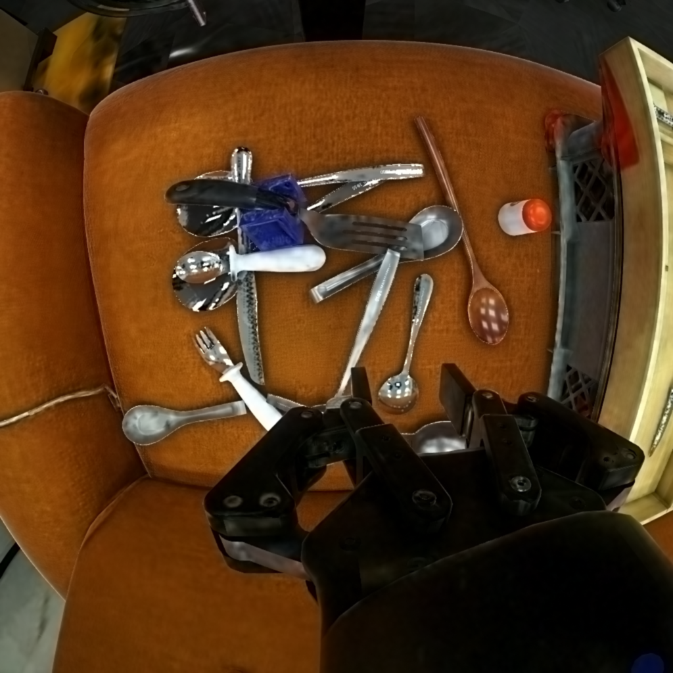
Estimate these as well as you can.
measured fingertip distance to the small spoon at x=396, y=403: 0.164 metres
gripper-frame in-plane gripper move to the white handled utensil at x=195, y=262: 0.153 metres left; 0.055 metres up
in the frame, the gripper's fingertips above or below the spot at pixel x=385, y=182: Below
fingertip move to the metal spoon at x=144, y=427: 0.259 metres left; 0.129 metres down; 0.135 metres forward
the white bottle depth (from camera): 0.265 metres
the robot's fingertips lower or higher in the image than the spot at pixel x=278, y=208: Lower
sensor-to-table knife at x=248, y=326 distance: 0.304 metres
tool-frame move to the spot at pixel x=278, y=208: 0.080 metres left; 0.096 metres up; 0.110 metres forward
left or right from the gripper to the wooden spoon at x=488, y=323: Right
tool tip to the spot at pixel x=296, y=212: 0.163 metres
